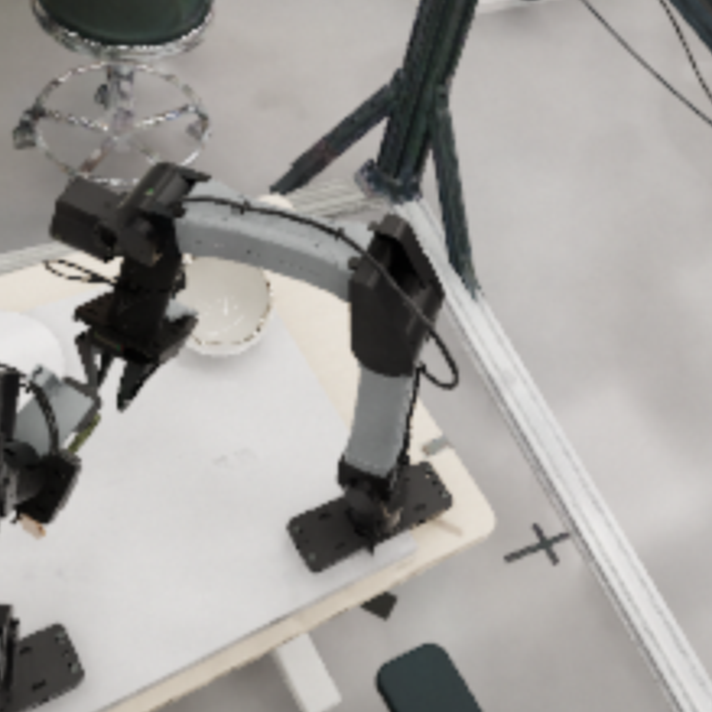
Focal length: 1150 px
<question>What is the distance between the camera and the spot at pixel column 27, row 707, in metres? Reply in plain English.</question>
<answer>About 1.21 meters.</answer>
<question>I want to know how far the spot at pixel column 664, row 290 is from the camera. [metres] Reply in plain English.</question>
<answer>I'd estimate 2.56 meters.</answer>
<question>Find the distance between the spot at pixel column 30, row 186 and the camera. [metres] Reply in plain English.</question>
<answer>It's roughly 2.42 meters from the lens.</answer>
